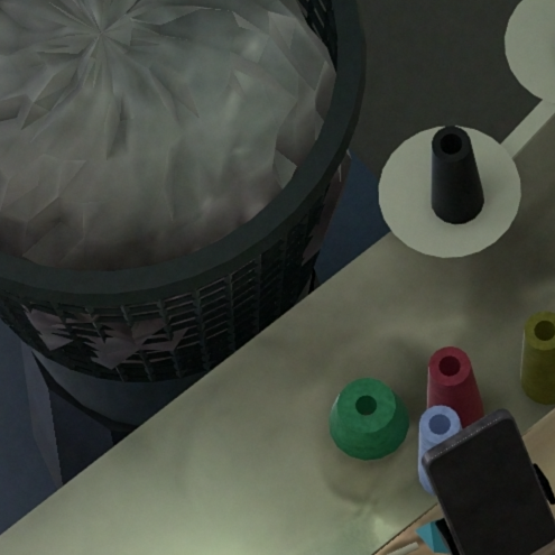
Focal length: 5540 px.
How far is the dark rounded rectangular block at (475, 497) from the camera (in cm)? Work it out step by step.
Real size ≈ 8.1 cm
Opposite edges: (441, 513), (535, 472)
Apparent size = √((535 - 441)² + (513 - 472)²) = 103 px
Distance from the camera = focal length × real size / apparent size = 5540 × 8.1 / 103 = 435.7 cm
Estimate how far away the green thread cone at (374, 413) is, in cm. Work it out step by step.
Real size ≈ 6.9 cm
Opposite edges: (344, 451), (393, 390)
Apparent size = √((393 - 344)² + (451 - 390)²) = 78 px
Distance from the camera = focal length × real size / apparent size = 5540 × 6.9 / 78 = 490.1 cm
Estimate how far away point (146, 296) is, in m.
4.561
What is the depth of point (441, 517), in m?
4.357
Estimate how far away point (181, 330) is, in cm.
475.0
